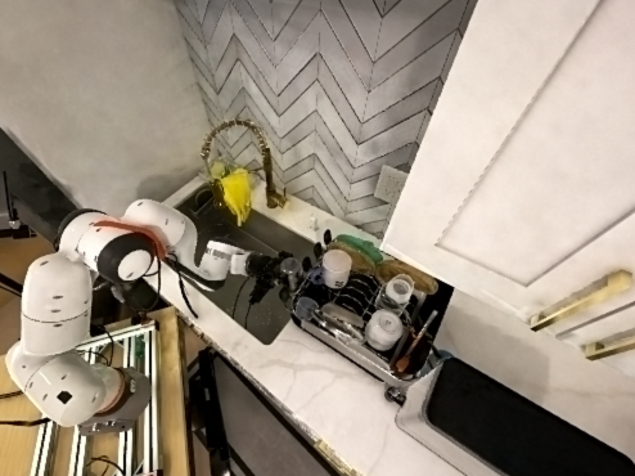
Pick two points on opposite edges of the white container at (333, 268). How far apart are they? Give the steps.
Actual span ≈ 11.3 cm
Opposite edges: (327, 285), (336, 249)
Span in pixels = √((336 - 327)² + (285 - 249)²) = 37 px
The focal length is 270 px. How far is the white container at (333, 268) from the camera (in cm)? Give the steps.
Distance = focal length × actual span / span in pixels = 270 × 11.3 / 37 = 82.5 cm
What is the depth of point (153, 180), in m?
1.128
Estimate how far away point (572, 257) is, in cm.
33.4
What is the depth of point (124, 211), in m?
1.089
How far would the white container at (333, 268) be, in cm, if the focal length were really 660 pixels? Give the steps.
Distance = focal length × actual span / span in pixels = 660 × 11.3 / 37 = 201.6 cm
